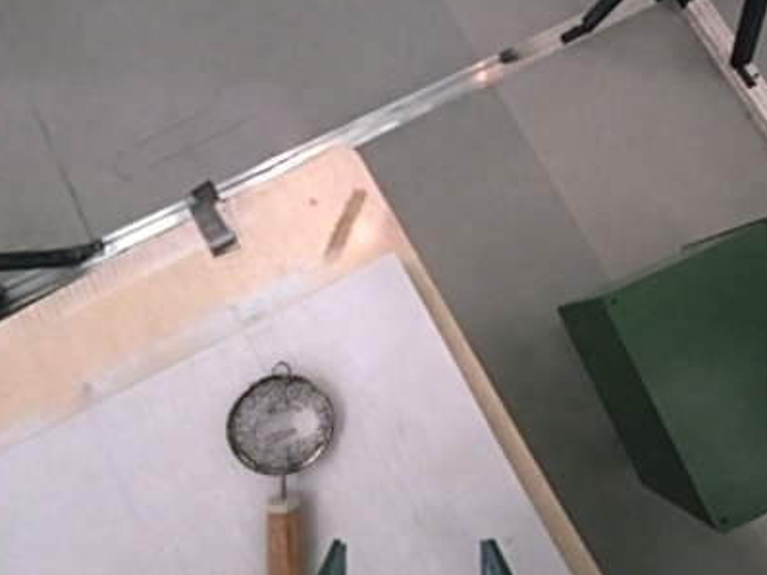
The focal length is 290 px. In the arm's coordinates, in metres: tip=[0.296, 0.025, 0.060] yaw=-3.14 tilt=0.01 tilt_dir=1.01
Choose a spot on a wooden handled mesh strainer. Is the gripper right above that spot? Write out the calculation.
Wooden handled mesh strainer: at (290, 566)
Spot straight below the gripper: (413, 490)
Offset right in the image ~ -0.080 m
Offset up in the image ~ -0.039 m
Image right, in the arm's axes = (cos(yaw), sin(yaw)) = (cos(-3.14), sin(-3.14)) = (-1.000, -0.002)
Image up, in the arm's axes = (-sin(yaw), cos(yaw)) = (0.002, -1.000)
Move = offset right * image right + offset up * image up = -0.080 * (-1.000, -0.002) + (-0.039) * (0.002, -1.000) = (0.080, 0.039) m
Goal = tip + move = (0.296, 0.025) + (0.080, 0.039) = (0.376, 0.064) m
Distance to move = sqrt(0.080**2 + 0.039**2) = 0.089 m
Lined up (within 0.02 m)? 0.089 >= 0.02, so no
